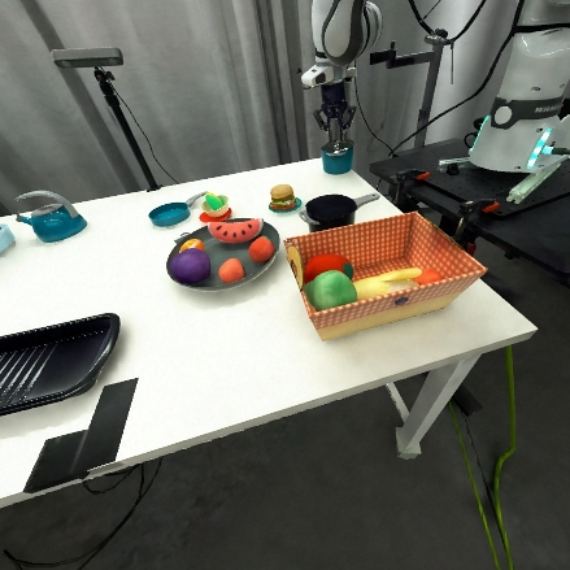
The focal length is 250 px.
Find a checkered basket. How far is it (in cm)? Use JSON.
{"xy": [362, 249], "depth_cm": 48.6}
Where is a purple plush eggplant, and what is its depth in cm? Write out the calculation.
Location: (187, 261)
Endpoints: (190, 248), (190, 282)
Apparent size = 282 - 248 = 34 px
Real size ~ 6.8 cm
Distance = focal length * real size / apparent size = 250 * 6.8 / 34 = 50.0 cm
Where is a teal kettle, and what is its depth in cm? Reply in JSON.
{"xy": [61, 226], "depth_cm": 71.2}
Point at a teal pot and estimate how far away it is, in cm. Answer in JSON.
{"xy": [342, 164], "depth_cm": 86.1}
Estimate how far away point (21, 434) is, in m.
0.34
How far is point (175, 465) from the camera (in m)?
0.92
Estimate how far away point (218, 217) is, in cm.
73.4
